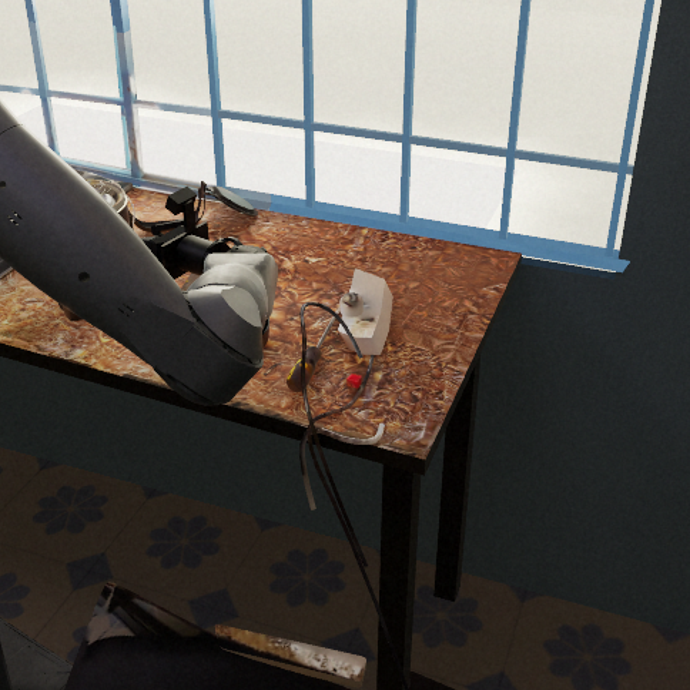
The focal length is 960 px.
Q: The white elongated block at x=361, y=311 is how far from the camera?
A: The depth is 1568 millimetres.
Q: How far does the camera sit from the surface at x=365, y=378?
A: Roughly 1433 millimetres.
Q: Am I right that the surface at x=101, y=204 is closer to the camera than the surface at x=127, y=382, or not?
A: Yep.
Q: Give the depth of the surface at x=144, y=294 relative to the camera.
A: 945 millimetres.
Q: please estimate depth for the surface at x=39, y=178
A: The depth is 919 millimetres.
